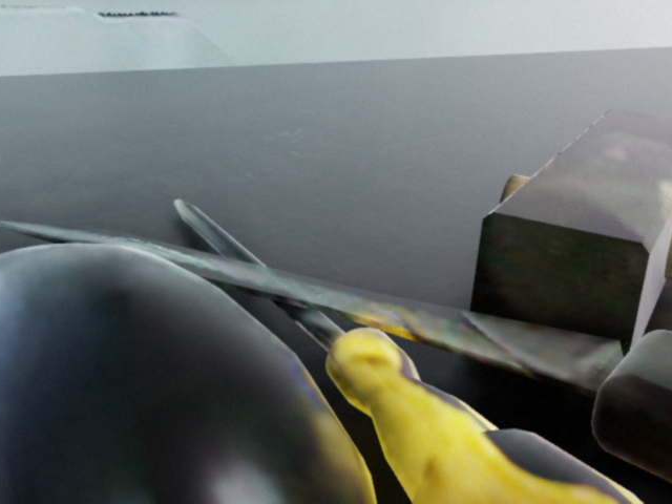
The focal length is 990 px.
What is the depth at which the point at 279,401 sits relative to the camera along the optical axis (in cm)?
13.4

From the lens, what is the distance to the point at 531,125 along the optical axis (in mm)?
462

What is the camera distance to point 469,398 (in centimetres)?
20.2

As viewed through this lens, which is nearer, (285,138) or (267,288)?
(267,288)

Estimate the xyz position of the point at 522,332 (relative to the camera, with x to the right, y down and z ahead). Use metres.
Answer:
(0.039, 0.017, 0.206)

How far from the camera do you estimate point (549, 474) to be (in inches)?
4.93

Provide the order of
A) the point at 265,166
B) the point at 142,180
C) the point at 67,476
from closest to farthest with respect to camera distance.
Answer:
the point at 67,476 < the point at 142,180 < the point at 265,166

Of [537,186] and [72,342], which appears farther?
[537,186]

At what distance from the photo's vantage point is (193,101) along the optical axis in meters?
0.450

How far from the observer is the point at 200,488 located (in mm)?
119

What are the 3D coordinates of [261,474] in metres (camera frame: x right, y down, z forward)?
(-0.009, 0.028, 0.123)

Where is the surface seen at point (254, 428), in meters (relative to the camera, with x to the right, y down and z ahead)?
(-0.010, 0.023, 0.128)

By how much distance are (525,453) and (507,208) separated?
3.72 inches

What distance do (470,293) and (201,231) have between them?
74mm

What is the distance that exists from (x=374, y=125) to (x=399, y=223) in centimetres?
13.5

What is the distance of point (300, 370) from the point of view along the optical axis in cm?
15.0

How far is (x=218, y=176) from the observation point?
1.111ft

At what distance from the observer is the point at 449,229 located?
1.002 feet

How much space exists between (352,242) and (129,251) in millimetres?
114

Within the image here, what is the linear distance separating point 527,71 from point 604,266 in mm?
425

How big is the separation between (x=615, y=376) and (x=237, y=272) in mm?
85

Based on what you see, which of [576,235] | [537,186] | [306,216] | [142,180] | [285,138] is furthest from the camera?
[285,138]

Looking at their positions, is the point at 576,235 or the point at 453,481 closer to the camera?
the point at 453,481
